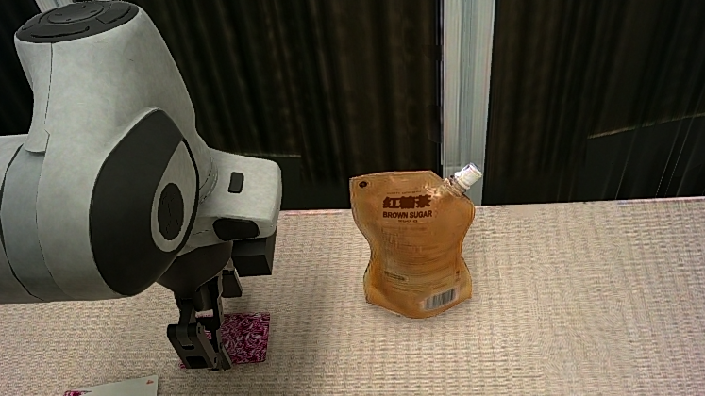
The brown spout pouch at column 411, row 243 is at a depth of 53.0 cm.
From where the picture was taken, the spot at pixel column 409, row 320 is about 60.9 cm away.
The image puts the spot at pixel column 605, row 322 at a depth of 58.4 cm.
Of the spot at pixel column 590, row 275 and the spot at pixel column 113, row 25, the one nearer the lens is the spot at pixel column 113, row 25.
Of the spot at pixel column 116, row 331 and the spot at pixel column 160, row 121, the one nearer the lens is the spot at pixel column 160, row 121.
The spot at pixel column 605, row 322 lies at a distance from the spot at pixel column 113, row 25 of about 49.6 cm.
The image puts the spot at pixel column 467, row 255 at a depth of 65.7 cm.
